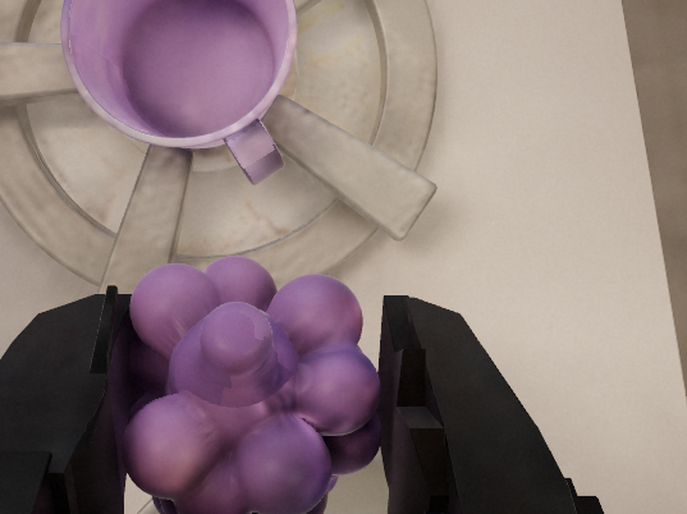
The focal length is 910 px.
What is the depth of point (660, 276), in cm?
25.8
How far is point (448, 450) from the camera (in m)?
0.106
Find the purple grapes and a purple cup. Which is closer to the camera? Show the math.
Purple grapes: at (248, 416), depth ≈ 11.8 cm
Purple cup: at (173, 46), depth ≈ 24.5 cm
Compare the depths: 11.8 < 24.5
Closer to the camera: purple grapes
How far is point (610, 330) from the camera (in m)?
0.258
